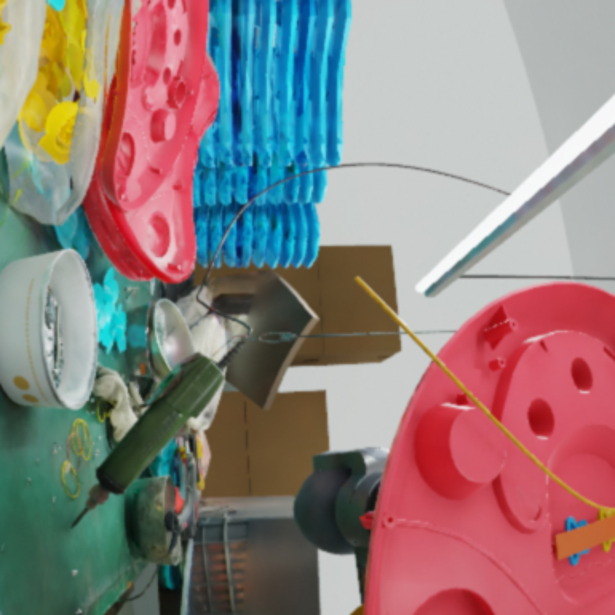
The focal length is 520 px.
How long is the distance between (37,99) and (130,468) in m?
0.38

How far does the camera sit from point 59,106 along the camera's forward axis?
1.319 ft

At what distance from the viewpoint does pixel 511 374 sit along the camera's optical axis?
24.1 centimetres

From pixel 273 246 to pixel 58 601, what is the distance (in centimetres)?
91.7

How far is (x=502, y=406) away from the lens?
0.23 meters

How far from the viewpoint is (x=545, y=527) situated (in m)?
0.22

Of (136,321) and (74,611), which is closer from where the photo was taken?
(74,611)

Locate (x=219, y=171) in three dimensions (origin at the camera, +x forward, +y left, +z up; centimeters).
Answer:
(105.7, 18.4, 28.4)

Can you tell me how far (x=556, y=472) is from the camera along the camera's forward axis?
248 mm

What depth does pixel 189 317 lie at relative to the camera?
1253 millimetres

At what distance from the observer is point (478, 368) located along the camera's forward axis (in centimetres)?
24.3

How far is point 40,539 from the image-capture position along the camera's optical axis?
415 millimetres

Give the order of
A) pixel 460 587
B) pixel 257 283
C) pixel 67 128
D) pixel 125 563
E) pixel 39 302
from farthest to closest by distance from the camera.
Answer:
pixel 257 283 > pixel 125 563 > pixel 67 128 > pixel 39 302 > pixel 460 587

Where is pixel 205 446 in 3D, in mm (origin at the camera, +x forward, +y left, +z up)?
(1113, 229, -304)

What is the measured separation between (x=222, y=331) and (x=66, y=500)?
0.82m

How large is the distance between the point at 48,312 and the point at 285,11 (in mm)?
608

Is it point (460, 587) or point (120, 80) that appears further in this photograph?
point (120, 80)

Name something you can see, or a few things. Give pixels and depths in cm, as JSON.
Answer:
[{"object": "red tray", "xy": [511, 526], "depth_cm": 21.3}, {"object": "green electric screwdriver", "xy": [190, 376], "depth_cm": 54.6}, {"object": "yellow plastic flower", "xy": [64, 112], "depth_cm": 41.0}]
